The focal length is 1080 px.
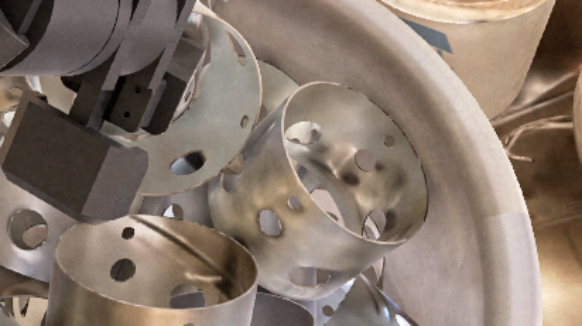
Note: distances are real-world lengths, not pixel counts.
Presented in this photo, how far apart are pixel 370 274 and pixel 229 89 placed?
233mm

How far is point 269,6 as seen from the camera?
0.656m

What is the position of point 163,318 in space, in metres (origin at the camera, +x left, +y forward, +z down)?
(0.059, 0.501, 0.071)

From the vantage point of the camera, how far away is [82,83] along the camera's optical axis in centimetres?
46.9

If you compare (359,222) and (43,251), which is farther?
(359,222)

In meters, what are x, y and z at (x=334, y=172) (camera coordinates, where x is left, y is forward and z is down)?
(-0.027, 0.670, 0.006)

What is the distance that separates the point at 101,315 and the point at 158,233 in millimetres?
99

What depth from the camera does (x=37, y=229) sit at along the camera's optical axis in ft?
2.692

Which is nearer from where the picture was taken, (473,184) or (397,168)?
(473,184)

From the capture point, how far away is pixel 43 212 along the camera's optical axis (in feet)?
1.939

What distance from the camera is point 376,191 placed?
2.138 feet

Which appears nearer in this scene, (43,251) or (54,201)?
(54,201)

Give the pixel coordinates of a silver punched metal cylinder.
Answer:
(214,116)

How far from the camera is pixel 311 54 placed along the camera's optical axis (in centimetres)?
66.8

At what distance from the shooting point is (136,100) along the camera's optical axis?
0.470 m

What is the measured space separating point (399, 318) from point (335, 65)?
15.9 centimetres

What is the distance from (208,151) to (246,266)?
71 millimetres

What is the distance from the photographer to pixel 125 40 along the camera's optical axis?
0.408 m
